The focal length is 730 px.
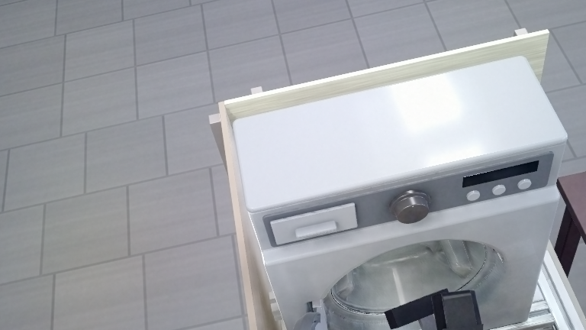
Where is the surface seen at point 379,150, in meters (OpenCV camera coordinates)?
(0.101, -0.017, 0.854)

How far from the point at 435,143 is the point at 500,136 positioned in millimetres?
74

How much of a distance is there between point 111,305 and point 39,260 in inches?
13.48

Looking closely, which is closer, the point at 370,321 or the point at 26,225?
the point at 370,321

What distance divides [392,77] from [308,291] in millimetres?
431

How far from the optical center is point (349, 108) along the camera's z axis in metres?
0.900

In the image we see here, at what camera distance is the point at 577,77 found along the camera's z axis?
2.635 meters

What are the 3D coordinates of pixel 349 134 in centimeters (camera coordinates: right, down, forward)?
(6.7, -3.6, 87.4)

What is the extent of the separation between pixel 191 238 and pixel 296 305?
149.8 cm

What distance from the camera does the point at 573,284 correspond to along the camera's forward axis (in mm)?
2155

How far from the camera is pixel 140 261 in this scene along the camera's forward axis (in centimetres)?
241.9

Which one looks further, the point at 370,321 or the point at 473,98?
the point at 370,321

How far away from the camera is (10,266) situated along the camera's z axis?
2482 millimetres

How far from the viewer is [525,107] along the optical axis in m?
0.862

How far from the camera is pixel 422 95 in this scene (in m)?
0.896

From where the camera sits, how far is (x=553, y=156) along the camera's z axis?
2.783 ft
